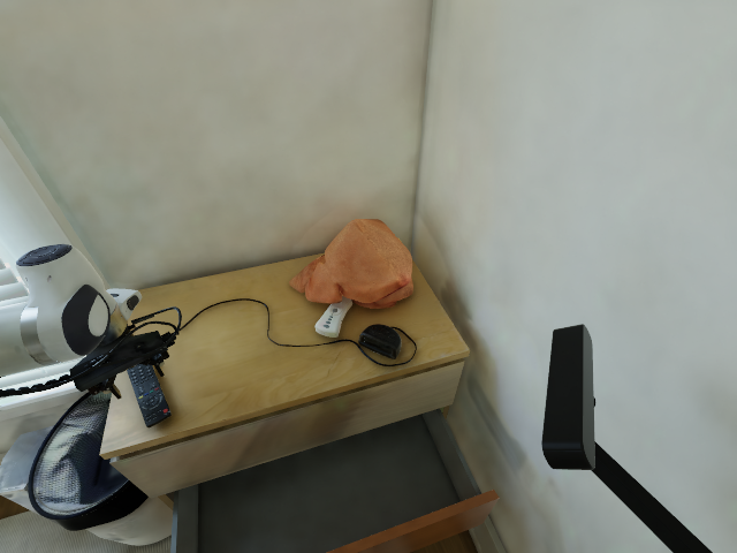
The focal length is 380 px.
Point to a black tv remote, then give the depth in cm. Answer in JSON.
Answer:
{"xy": [153, 401], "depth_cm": 79.3}

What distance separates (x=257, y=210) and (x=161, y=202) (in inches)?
9.34

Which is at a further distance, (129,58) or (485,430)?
(485,430)

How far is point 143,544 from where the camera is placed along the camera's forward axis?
4.116 ft

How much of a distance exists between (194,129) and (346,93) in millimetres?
375

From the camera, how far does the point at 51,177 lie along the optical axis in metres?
0.85

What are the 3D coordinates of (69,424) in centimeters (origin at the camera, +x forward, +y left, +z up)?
(115.5, 91.1, -45.1)

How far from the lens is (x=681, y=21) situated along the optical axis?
40.5 cm

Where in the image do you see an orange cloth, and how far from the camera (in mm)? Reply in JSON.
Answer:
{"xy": [358, 265], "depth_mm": 937}

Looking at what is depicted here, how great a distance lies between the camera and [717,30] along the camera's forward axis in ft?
1.23

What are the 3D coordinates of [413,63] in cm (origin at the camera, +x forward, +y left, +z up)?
(95.9, -11.5, 53.7)

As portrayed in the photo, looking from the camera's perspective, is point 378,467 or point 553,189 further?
point 378,467

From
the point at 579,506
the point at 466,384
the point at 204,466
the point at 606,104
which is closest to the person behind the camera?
the point at 606,104

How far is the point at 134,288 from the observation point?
109.7 cm

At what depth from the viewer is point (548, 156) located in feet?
2.06

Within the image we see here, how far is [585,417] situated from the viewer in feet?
1.09

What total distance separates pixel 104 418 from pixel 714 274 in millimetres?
1477

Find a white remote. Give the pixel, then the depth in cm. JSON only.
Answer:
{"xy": [329, 320], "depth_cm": 94.4}

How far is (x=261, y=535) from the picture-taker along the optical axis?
1.03m

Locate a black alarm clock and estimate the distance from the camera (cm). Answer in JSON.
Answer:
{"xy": [390, 348], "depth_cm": 88.2}

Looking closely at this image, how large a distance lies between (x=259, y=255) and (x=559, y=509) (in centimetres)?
100.0
